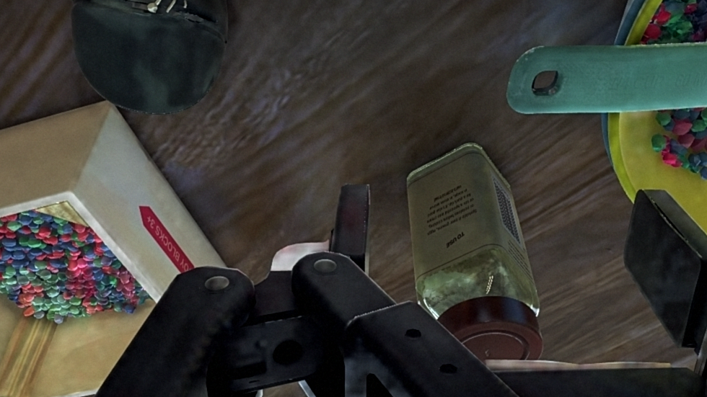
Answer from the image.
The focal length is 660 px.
From the end effector fingertips to point (622, 338) it is 32 centimeters.
Counting only the direction the gripper points, point (214, 225) is ahead of the jaw tips by 17 centimeters.
In the camera picture, the vertical way to aim at point (214, 225) is down.
Relative to the gripper, point (214, 225) is on the left.
